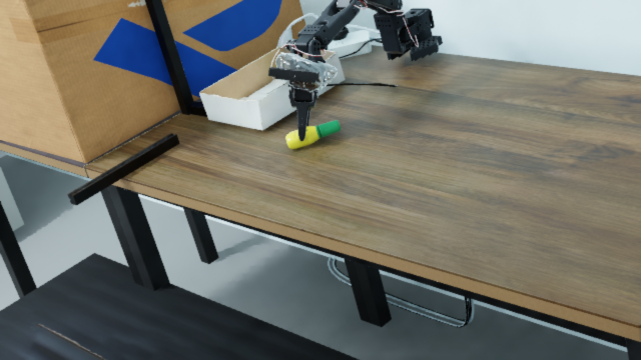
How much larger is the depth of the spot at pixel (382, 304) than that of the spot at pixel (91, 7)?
Along the optical axis, the spot at pixel (382, 304) is offset behind the spot at pixel (91, 7) by 0.64 m.

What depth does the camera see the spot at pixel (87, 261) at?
Judging by eye, the spot at pixel (87, 261) is 2.48 m from the camera.

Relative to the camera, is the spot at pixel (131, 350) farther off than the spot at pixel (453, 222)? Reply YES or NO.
YES

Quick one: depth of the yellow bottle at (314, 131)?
The z-distance from the camera to the yellow bottle at (314, 131) is 1.98 m.

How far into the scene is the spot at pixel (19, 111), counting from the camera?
The z-distance from the camera to the spot at pixel (19, 111) is 2.27 m.

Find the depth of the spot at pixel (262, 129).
The camera sees the spot at pixel (262, 129) at a depth of 2.09 m.

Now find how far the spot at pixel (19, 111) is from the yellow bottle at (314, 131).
The spot at pixel (19, 111) lies at a distance from the yellow bottle at (314, 131) of about 0.67 m.

